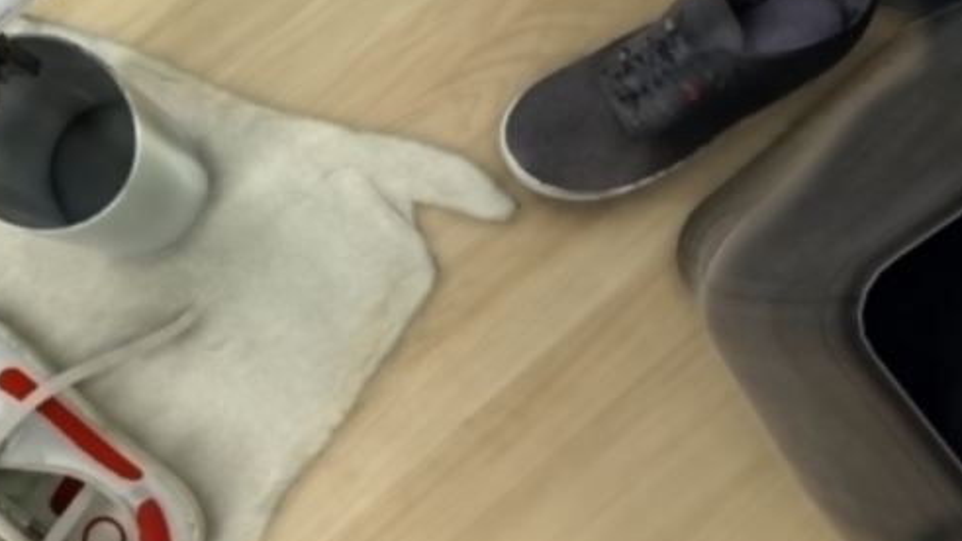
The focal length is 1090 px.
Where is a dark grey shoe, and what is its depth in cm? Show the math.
Position in the image: (723, 48)
Opposite edges: (659, 17), (726, 131)
Apparent span = √((726 − 659)² + (131 − 17)²) = 132 px
Physical span ≈ 7.6 cm
Distance = focal length × physical span ÷ apparent span = 1090 × 7.6 ÷ 132 = 62.8 cm
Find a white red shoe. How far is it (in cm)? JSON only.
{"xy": [83, 508], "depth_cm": 55.5}
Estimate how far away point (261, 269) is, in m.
0.635
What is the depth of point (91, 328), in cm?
62.6
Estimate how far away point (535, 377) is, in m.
0.632
